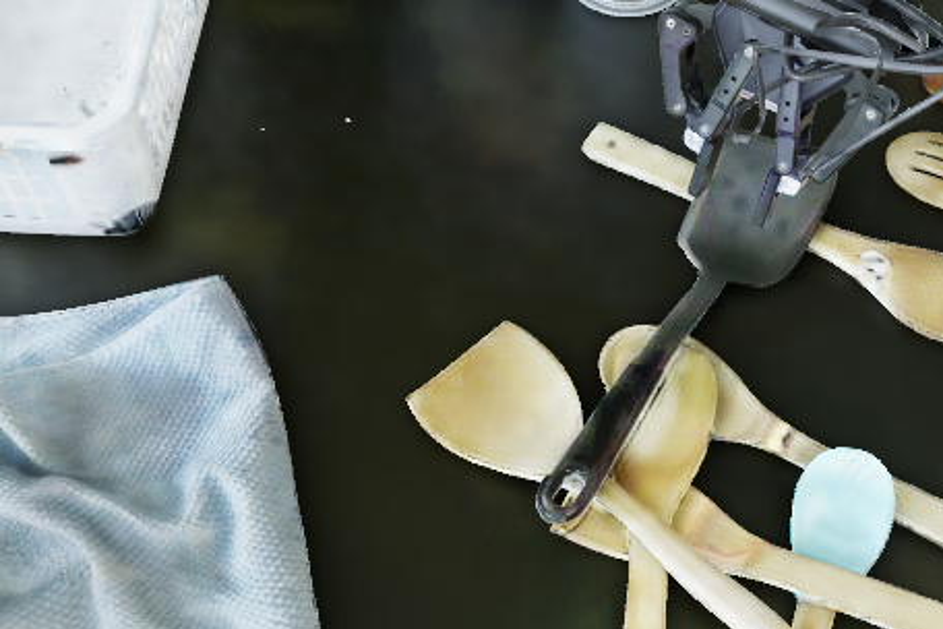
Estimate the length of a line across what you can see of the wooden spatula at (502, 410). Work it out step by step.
True span ≈ 8.6 cm
Edge pixels: (458, 455), (554, 358)
Span in the image = √((554 − 458)² + (455 − 358)²) = 136 px
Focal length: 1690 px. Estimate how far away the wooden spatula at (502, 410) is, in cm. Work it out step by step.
Depth = focal length × true span / span in the image = 1690 × 8.6 / 136 = 106.9 cm
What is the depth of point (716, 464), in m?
1.007
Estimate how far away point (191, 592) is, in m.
0.943
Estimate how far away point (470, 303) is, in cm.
106.3
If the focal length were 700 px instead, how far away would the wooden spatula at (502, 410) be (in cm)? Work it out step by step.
Depth = focal length × true span / span in the image = 700 × 8.6 / 136 = 44.3 cm
